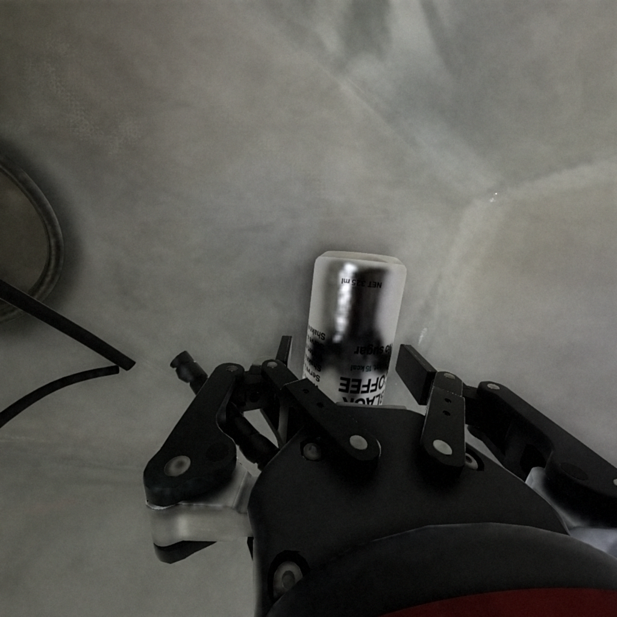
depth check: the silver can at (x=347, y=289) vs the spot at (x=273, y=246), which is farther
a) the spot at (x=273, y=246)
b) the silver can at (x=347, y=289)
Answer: a) the spot at (x=273, y=246)
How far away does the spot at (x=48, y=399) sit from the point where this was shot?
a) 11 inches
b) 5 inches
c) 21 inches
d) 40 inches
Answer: b) 5 inches
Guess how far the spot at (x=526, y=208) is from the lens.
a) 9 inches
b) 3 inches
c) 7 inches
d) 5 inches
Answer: c) 7 inches
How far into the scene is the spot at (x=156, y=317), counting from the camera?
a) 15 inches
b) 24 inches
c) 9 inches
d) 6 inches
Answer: d) 6 inches
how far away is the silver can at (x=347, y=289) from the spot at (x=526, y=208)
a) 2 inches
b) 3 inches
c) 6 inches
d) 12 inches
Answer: c) 6 inches
